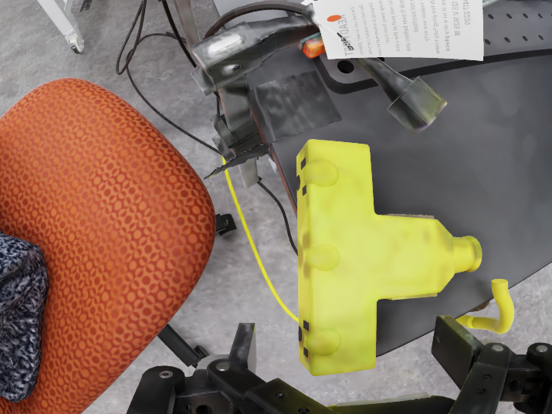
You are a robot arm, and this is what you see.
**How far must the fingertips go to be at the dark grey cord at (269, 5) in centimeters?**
Roughly 18 centimeters.

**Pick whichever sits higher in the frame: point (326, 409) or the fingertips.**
In the frame, the fingertips appear higher than point (326, 409).

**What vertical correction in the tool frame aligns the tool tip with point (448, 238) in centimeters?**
Move 4 centimeters up.

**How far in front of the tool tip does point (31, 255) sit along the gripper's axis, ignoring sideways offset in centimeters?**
Estimated 23 centimeters.

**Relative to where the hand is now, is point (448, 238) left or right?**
Pretty sure it's right.

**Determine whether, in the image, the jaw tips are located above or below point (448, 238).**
In the image, the jaw tips are below point (448, 238).

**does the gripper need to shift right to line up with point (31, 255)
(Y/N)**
N

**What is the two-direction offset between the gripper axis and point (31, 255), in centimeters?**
Move 38 centimeters left and 2 centimeters down.

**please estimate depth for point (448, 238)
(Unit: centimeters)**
Estimated at 17 centimeters.

